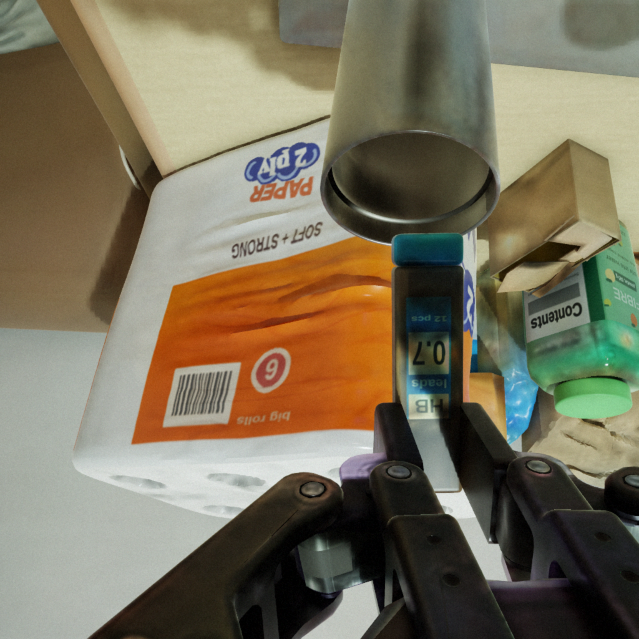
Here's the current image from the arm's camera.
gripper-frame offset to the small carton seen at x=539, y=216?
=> right: 6.4 inches / up: 1.3 inches / forward: 13.6 inches
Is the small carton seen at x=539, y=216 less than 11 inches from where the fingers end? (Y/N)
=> N
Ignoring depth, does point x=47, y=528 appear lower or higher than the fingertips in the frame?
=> lower
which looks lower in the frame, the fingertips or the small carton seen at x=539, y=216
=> the fingertips
